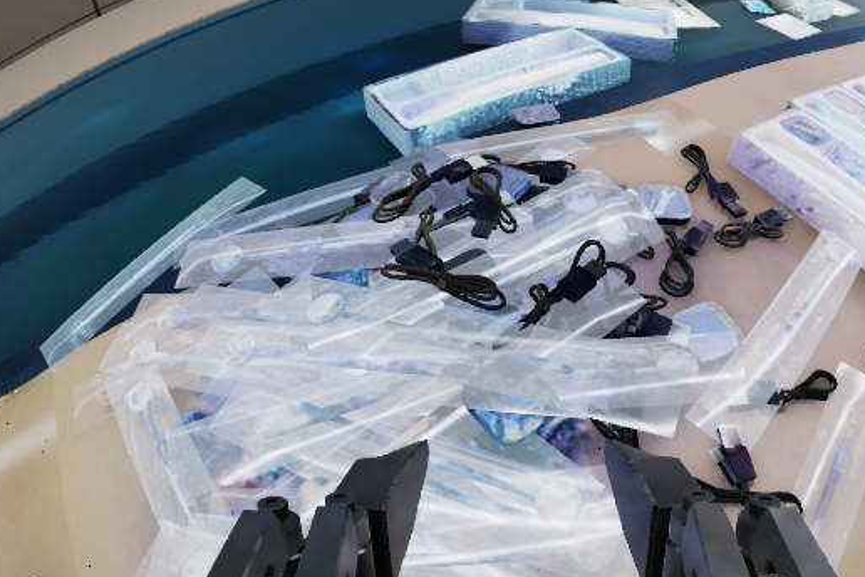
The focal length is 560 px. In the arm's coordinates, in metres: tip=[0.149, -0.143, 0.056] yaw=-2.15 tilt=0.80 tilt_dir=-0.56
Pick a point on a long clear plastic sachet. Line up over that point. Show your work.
Long clear plastic sachet: at (832, 514)
Where the gripper would land: (517, 531)
Offset right in the image ≈ 0.169 m
Offset up in the image ≈ 0.002 m
Image right, in the arm's axes = (cos(yaw), sin(yaw)) = (cos(-2.15), sin(-2.15)) = (-0.547, -0.837)
Image up, in the arm's axes = (-sin(yaw), cos(yaw)) = (0.837, -0.547)
Move = offset right × image right + offset up × image up = 0.169 × (-0.547, -0.837) + 0.002 × (0.837, -0.547) = (-0.091, -0.143) m
Target = tip + move = (0.149, -0.143) + (-0.091, -0.143) = (0.058, -0.286) m
Distance to move = √((-0.091)² + (-0.143)²) = 0.169 m
Lined up before moving (within 0.02 m)? 0.169 ≥ 0.02, so no
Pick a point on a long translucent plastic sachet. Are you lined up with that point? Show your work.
Long translucent plastic sachet: at (782, 351)
Where the gripper would land: (517, 531)
Offset right in the image ≈ 0.165 m
Offset up in the image ≈ 0.108 m
Image right, in the arm's axes = (cos(yaw), sin(yaw)) = (cos(-2.15), sin(-2.15)) = (-0.547, -0.837)
Image up, in the arm's axes = (-sin(yaw), cos(yaw)) = (0.837, -0.547)
Move = offset right × image right + offset up × image up = 0.165 × (-0.547, -0.837) + 0.108 × (0.837, -0.547) = (0.000, -0.197) m
Target = tip + move = (0.149, -0.143) + (0.000, -0.197) = (0.149, -0.340) m
Distance to move = √(0.000² + (-0.197)²) = 0.197 m
Lined up (within 0.02 m)? 0.197 ≥ 0.02, so no
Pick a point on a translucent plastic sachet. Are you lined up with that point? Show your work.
Translucent plastic sachet: at (607, 376)
Where the gripper would land: (517, 531)
Offset right in the image ≈ 0.040 m
Offset up in the image ≈ 0.056 m
Image right, in the arm's axes = (cos(yaw), sin(yaw)) = (cos(-2.15), sin(-2.15)) = (-0.547, -0.837)
Image up, in the arm's axes = (-sin(yaw), cos(yaw)) = (0.837, -0.547)
Move = offset right × image right + offset up × image up = 0.040 × (-0.547, -0.837) + 0.056 × (0.837, -0.547) = (0.025, -0.064) m
Target = tip + move = (0.149, -0.143) + (0.025, -0.064) = (0.174, -0.207) m
Distance to move = √(0.025² + (-0.064)²) = 0.069 m
Lined up (within 0.02 m)? 0.069 ≥ 0.02, so no
